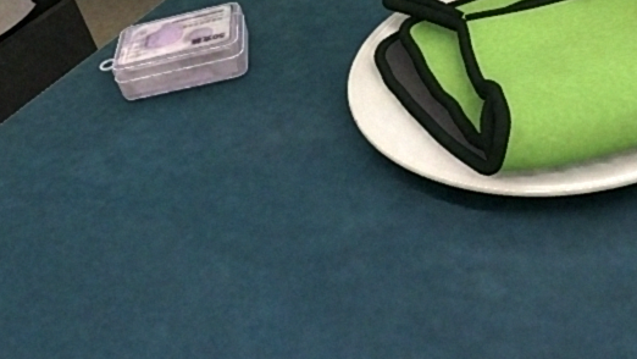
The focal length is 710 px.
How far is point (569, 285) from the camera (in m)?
0.30
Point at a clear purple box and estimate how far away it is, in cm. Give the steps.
Position in the image: (187, 38)
Opposite edges: (103, 70), (247, 36)
Span in the image = √((247 - 103)² + (70 - 36)²) = 148 px
Real span ≈ 10.2 cm
Distance from the camera = focal length × real span / span in the image = 710 × 10.2 / 148 = 48.9 cm
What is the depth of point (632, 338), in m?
0.28
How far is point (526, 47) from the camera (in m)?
0.38
